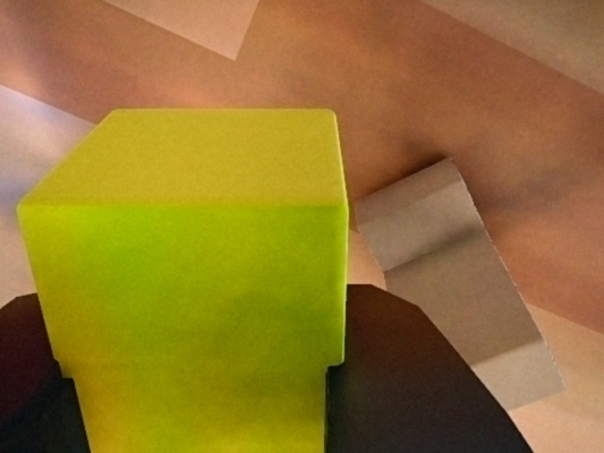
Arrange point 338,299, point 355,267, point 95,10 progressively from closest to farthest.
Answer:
point 338,299 → point 95,10 → point 355,267

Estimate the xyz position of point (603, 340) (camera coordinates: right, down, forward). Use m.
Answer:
(0.092, 0.035, 0.180)

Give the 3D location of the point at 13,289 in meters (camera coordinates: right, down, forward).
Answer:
(-0.084, 0.018, 0.174)

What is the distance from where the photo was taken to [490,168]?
0.154m

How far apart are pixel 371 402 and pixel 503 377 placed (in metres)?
0.068

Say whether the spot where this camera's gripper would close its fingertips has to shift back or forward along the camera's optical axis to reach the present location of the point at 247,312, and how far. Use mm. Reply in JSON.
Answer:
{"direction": "back", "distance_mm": 25}

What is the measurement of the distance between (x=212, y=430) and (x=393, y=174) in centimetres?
10.4

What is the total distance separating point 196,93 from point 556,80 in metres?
0.087

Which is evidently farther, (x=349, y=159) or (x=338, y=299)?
(x=349, y=159)

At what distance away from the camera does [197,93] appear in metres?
0.145

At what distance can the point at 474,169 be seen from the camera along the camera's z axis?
15.4 cm

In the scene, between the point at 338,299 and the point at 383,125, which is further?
the point at 383,125

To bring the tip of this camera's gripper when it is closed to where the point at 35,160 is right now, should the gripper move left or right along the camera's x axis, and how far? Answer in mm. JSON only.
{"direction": "left", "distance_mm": 59}

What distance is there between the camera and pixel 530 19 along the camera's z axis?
0.446 ft

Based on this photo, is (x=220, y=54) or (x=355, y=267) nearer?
(x=220, y=54)

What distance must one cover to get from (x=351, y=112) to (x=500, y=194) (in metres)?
0.046

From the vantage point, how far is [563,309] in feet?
0.573

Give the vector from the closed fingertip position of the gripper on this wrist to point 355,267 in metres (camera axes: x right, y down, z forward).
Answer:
(0.025, -0.002, 0.088)

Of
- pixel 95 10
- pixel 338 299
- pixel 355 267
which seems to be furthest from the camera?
pixel 355 267

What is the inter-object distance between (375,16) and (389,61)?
0.011 metres

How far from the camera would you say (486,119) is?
0.147m

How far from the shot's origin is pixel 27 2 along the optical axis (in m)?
0.136

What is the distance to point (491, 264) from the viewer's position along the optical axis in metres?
0.132

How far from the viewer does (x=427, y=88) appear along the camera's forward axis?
144 millimetres

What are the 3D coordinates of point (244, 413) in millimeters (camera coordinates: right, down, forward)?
(-6, 19, 62)

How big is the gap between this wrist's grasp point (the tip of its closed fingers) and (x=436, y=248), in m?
0.080
